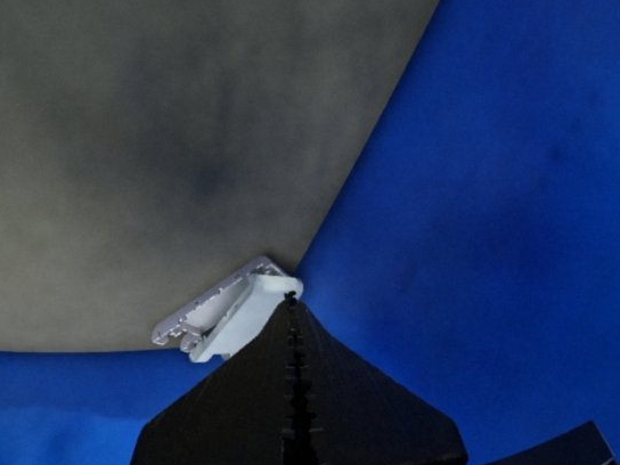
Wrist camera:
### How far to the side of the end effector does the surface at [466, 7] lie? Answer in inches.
right: 3.2 inches

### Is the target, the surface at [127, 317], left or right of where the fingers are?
left

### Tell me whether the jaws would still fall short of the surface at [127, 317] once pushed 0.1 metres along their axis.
no

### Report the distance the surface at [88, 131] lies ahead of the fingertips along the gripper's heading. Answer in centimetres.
2.3 centimetres

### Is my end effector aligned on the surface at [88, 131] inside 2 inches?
no

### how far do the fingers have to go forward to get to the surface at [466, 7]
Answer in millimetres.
51 millimetres

